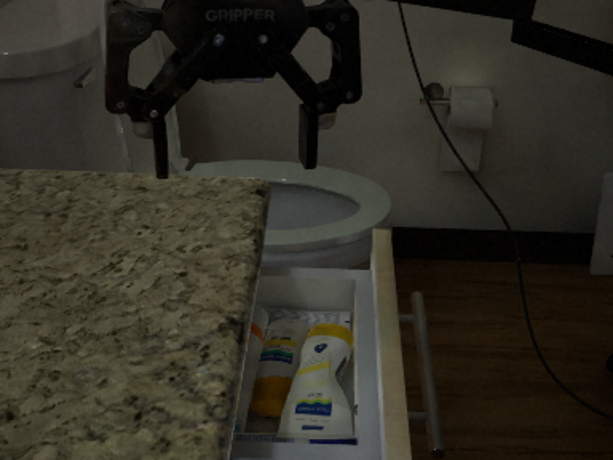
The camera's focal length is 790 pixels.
What's the z-distance of pixel (487, 18) from the camera?
(a) 6.0 feet
(b) 4.2 feet
(a) 6.0 feet
distance pixel (540, 448) and the white lotion tube at (308, 416)
(a) 6.0 feet
(b) 3.6 feet
(b) 3.6 feet
Pixel (505, 246) and the toilet seat at (375, 197): distance?
(a) 1.6 feet
(b) 2.3 feet
(b) 2.3 feet
Can you tell if pixel (540, 448) is closer to the camera than the white lotion tube at (308, 416)?
(a) Yes
(b) No
(b) No
